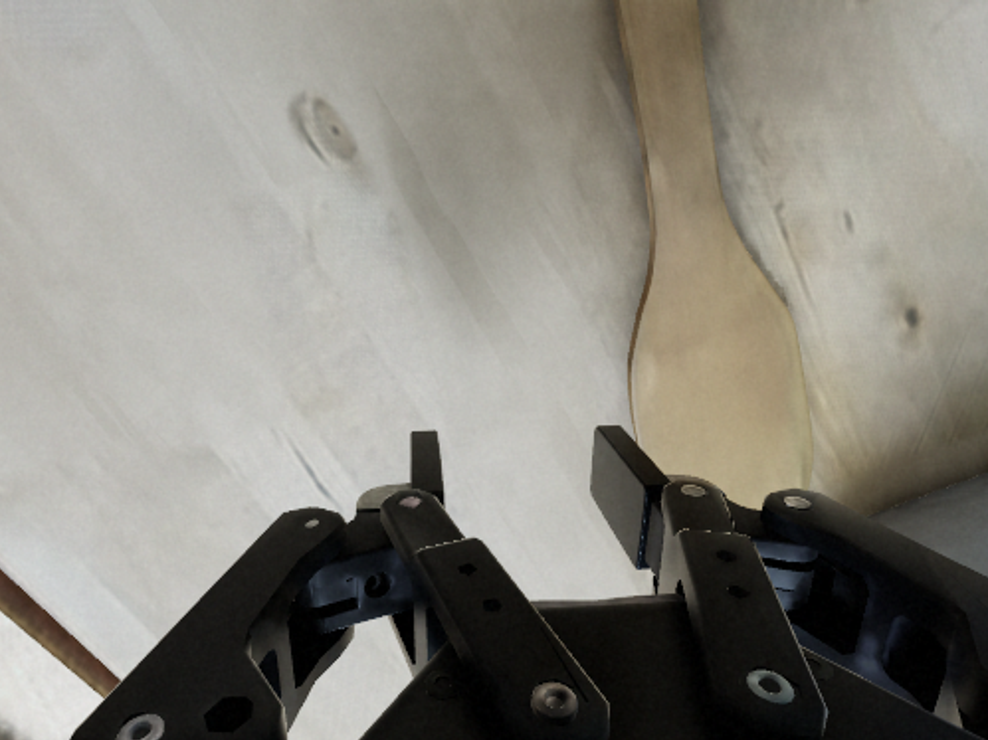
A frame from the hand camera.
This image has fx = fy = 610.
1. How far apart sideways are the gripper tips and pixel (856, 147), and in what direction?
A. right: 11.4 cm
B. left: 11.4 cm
A. right: 11.4 cm
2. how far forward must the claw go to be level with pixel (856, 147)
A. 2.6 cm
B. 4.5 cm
B. 4.5 cm
